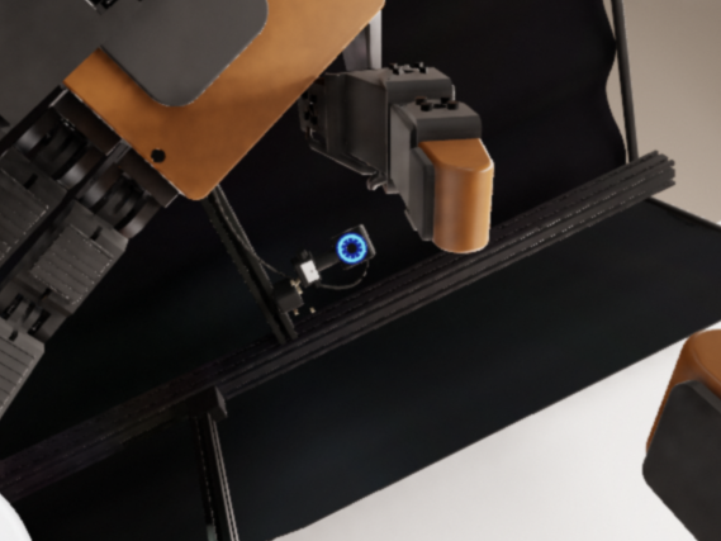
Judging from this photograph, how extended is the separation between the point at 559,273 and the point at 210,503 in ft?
2.980

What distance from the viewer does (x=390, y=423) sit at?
1319 mm

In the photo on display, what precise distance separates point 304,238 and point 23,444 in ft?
2.769

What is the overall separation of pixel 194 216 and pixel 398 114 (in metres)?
1.287

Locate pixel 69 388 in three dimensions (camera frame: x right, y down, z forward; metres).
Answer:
(-0.707, 0.286, 1.650)

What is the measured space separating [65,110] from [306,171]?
48.47 inches

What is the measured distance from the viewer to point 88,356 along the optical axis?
5.426 ft

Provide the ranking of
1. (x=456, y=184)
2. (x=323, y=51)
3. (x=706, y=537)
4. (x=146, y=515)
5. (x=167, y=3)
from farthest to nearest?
(x=146, y=515) → (x=323, y=51) → (x=167, y=3) → (x=456, y=184) → (x=706, y=537)

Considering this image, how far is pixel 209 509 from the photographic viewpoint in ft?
3.731

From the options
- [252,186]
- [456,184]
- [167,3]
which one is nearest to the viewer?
[456,184]

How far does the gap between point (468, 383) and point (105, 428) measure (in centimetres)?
72.3

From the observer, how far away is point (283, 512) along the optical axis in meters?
1.222

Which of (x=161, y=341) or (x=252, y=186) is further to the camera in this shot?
(x=161, y=341)

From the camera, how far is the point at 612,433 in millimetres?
1693

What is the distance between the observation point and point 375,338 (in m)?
1.610

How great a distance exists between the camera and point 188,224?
146.1 centimetres

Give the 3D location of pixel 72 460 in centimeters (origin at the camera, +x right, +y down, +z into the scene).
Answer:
(-57.3, 37.9, 135.3)

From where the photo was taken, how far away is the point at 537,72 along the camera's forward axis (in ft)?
4.960

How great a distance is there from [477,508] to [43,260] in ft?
5.152

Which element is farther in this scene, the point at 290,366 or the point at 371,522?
the point at 371,522

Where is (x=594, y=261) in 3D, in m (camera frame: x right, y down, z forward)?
(0.534, -0.020, 1.551)

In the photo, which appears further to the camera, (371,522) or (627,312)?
(371,522)

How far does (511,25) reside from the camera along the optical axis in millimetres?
1469
